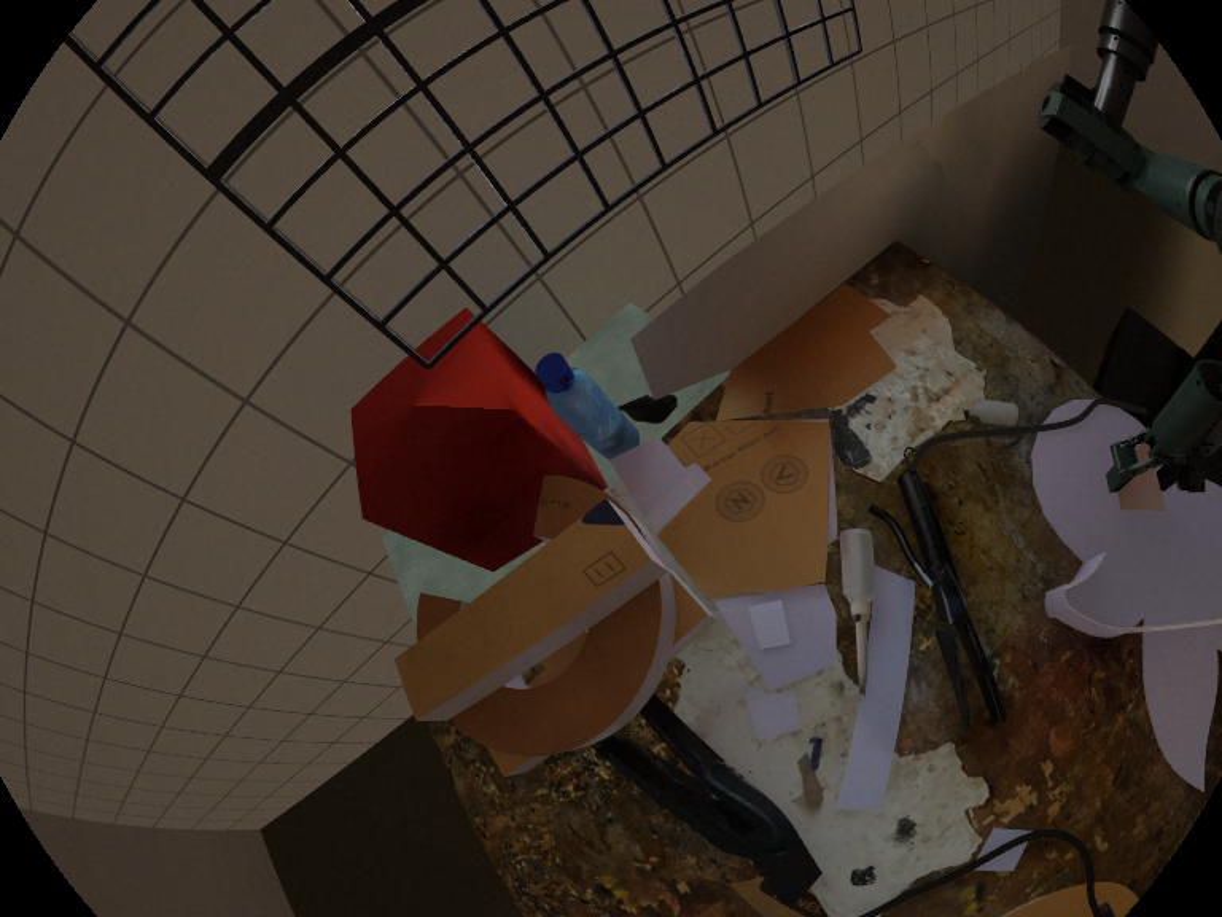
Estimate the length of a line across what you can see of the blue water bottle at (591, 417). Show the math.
Physical span ≈ 6.2 cm
Endpoints: (574, 432), (610, 401)
Span in the image = √((610 − 574)² + (432 − 401)²) = 48 px
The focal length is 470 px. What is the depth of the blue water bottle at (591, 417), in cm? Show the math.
Depth = focal length × physical span / span in the image = 470 × 6.2 / 48 = 60.7 cm
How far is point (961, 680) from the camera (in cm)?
32.3
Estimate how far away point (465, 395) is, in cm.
49.2
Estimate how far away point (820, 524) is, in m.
0.479
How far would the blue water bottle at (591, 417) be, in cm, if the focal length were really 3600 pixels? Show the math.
Depth = focal length × physical span / span in the image = 3600 × 6.2 / 48 = 465.0 cm
